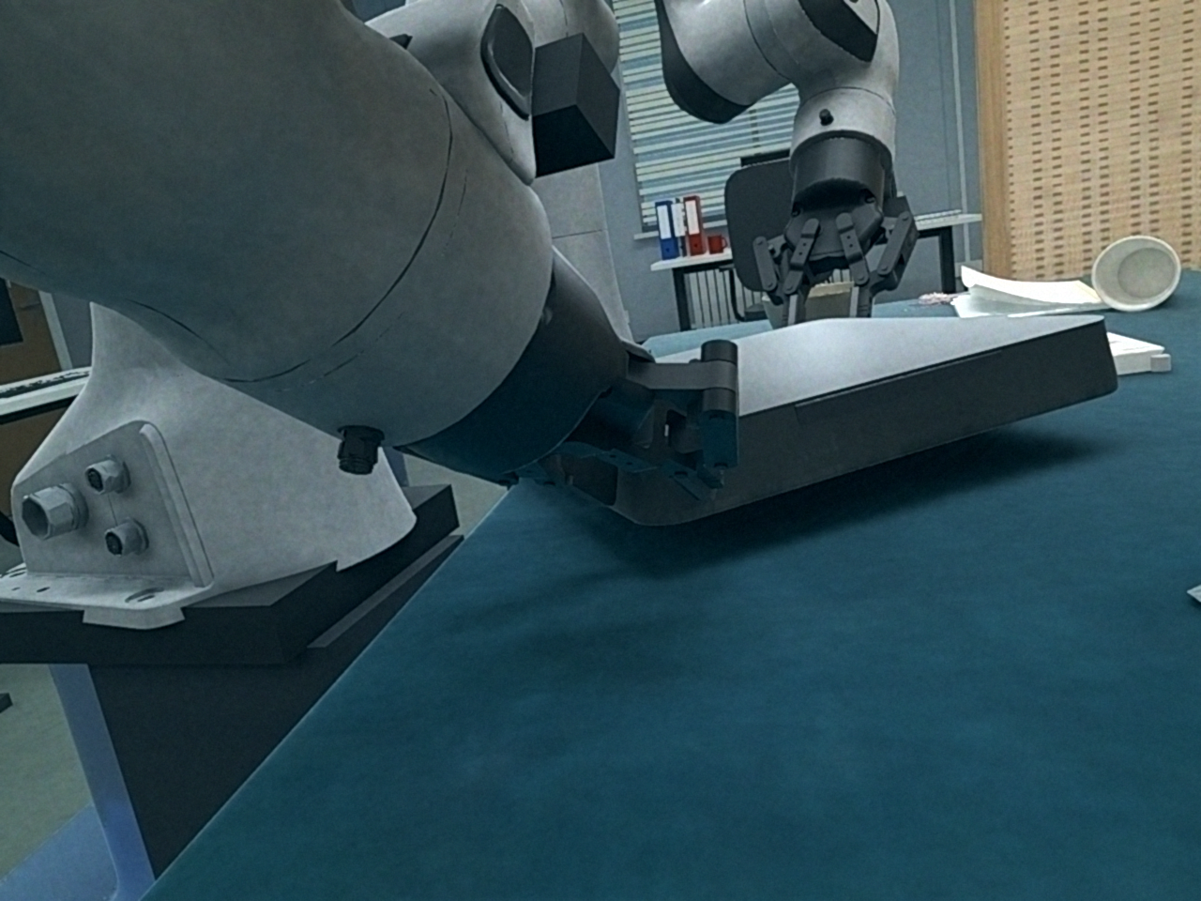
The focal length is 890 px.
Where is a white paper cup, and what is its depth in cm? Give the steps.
Location: (1135, 263)
Endpoints: (1135, 236), (1135, 310)
Apparent size = 310 - 236 = 74 px
Real size ≈ 7.2 cm
Distance = focal length * real size / apparent size = 890 * 7.2 / 74 = 86.6 cm
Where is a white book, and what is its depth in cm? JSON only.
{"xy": [995, 294], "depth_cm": 107.5}
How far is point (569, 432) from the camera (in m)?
0.263
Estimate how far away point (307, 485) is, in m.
0.414
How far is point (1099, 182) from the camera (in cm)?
123.8
